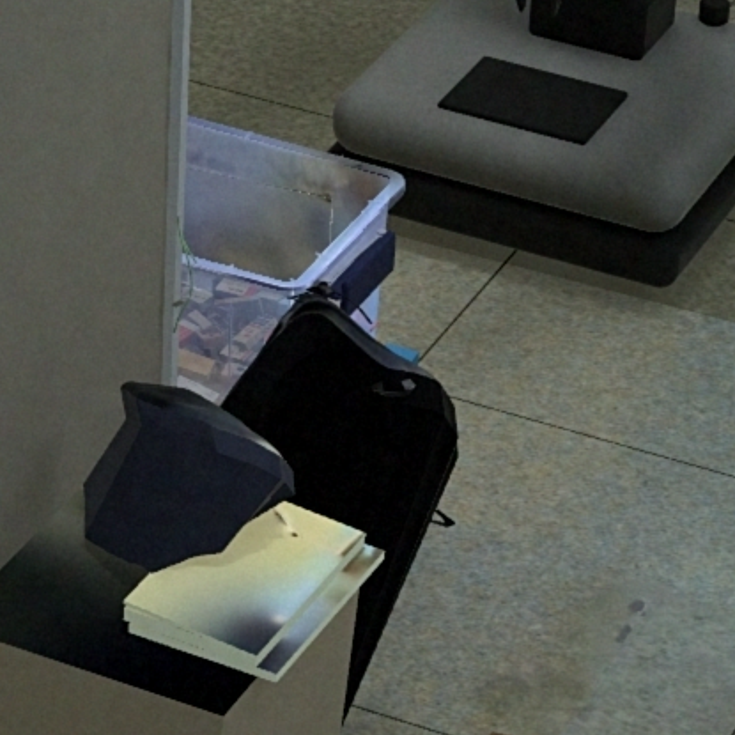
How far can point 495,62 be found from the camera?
202.77 inches

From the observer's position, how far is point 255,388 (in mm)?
4072

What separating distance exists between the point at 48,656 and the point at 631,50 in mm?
1715

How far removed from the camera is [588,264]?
197.54 inches

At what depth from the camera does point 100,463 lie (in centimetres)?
395.5

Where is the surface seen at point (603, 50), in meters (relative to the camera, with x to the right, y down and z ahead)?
(0.303, -0.407, 5.200)

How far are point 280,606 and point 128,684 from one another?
6.65 inches

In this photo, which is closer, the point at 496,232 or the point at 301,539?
the point at 301,539

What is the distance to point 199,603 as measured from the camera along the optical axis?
12.382ft

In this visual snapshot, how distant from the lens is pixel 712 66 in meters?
5.187

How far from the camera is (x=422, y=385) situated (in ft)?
13.274

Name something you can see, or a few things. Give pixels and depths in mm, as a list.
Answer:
- dark angular block (139,496): 3852 mm

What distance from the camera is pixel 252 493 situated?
382.8 cm

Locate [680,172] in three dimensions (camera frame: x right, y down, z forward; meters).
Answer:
(0.384, -0.239, 4.965)

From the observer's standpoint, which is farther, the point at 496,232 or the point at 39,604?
the point at 496,232

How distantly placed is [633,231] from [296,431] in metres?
0.993

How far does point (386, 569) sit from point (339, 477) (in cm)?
11.3

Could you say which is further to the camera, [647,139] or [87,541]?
[647,139]
